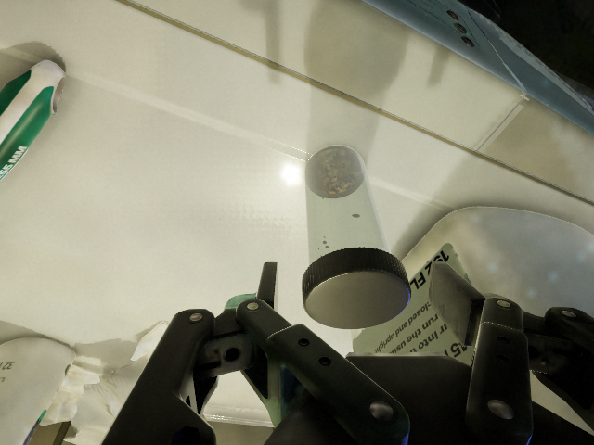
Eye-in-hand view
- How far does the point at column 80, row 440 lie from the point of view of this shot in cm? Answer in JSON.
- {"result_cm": 37.6}
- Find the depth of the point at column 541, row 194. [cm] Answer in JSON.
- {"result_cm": 23.7}
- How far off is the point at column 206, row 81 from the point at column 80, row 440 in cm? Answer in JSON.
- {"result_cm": 44.0}
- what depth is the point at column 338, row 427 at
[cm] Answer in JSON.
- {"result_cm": 7.1}
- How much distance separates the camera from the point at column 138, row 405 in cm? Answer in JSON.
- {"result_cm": 7.2}
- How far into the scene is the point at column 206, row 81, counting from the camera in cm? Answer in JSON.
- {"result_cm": 17.9}
